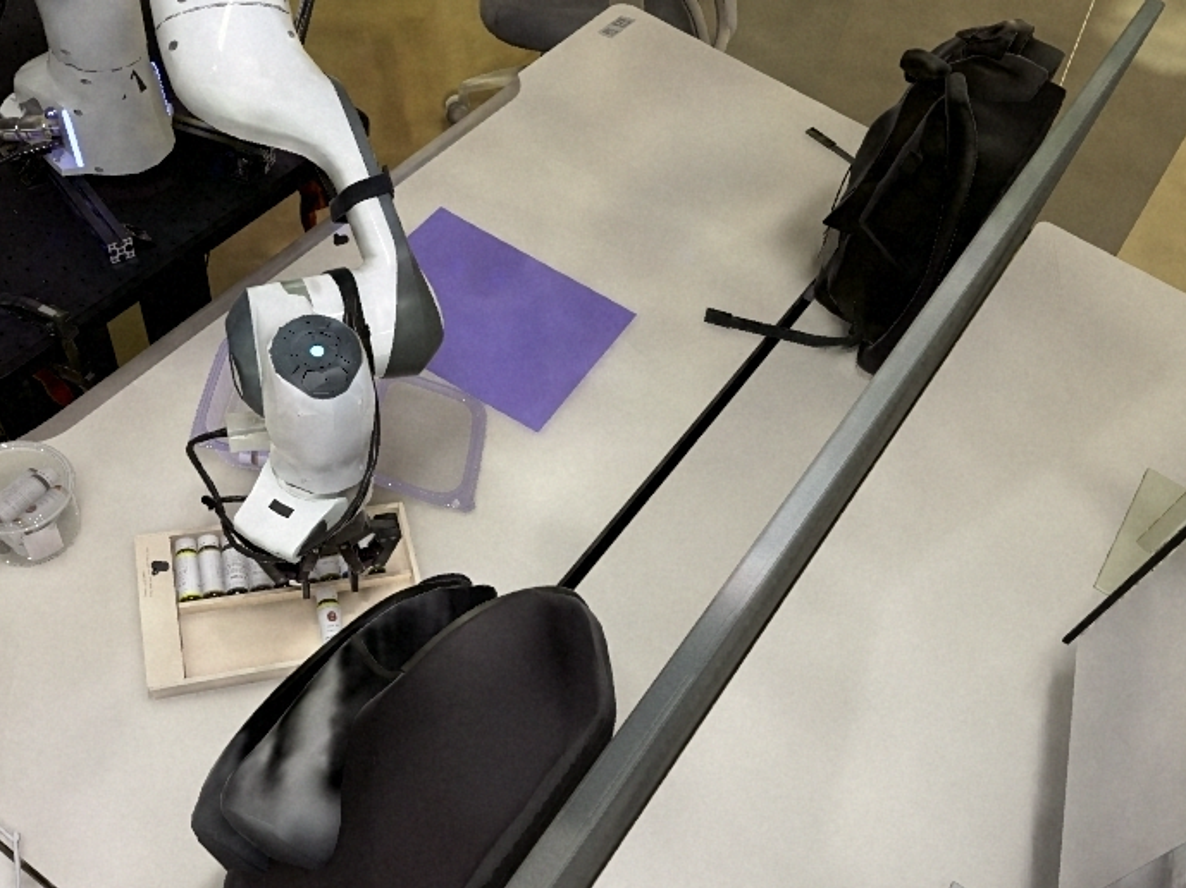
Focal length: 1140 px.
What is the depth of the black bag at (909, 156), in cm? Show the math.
Real size ≈ 49.4 cm
Opposite edges: (778, 338), (1008, 20)
Size in pixels = √((1008 - 778)² + (338 - 20)²) = 392 px
Depth = focal length × real size / size in pixels = 1140 × 49.4 / 392 = 143.7 cm
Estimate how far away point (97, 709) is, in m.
1.125
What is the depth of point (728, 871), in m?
1.129
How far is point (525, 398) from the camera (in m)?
1.439
